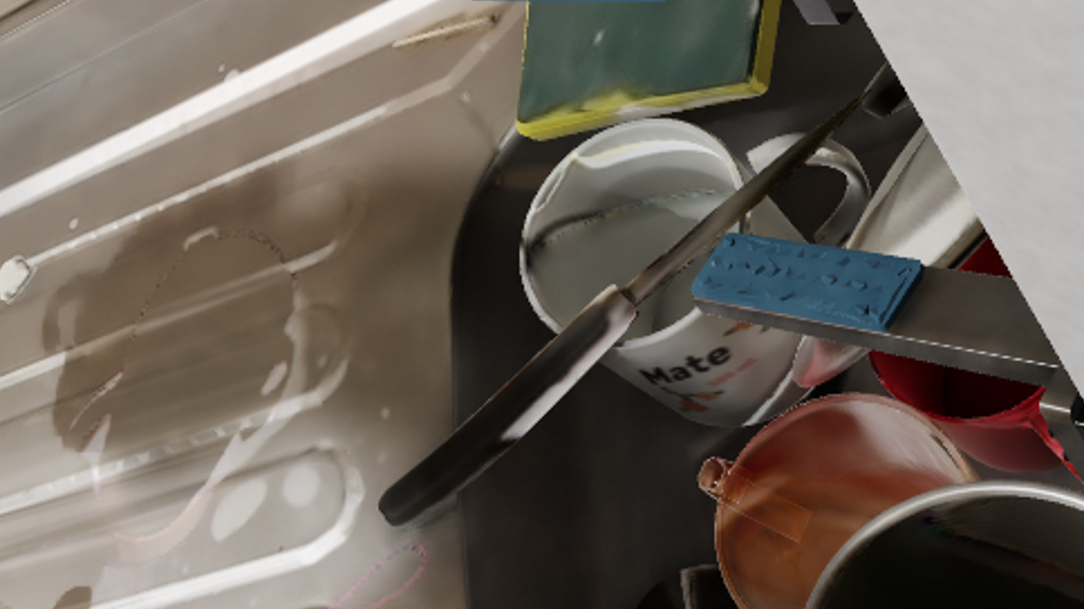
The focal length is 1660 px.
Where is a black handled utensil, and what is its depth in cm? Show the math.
Position in the image: (404, 500)
Edge pixels: (388, 523), (845, 105)
Apparent size = sqrt((845 - 388)^2 + (523 - 105)^2) = 619 px
Physical size ≈ 22.1 cm
Distance from the camera = focal length * physical size / apparent size = 1660 * 22.1 / 619 = 59.3 cm
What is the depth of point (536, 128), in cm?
65.1
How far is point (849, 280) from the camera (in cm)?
35.7
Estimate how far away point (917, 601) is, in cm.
48.6
